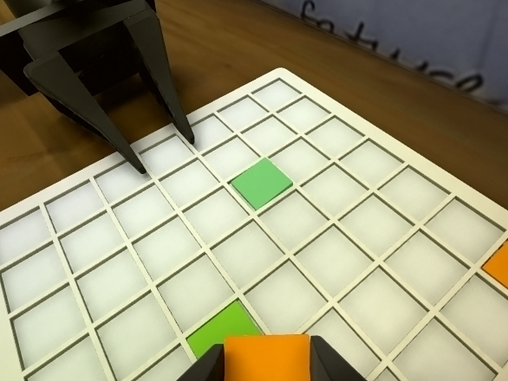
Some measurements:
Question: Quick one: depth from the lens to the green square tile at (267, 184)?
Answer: The green square tile at (267, 184) has a depth from the camera of 208 millimeters.

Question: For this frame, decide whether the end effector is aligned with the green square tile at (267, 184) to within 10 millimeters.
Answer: No.

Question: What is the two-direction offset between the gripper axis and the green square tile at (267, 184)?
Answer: The in-plane displacement from the gripper axis to the green square tile at (267, 184) amounts to 1 millimeter to the left and 25 millimeters up.

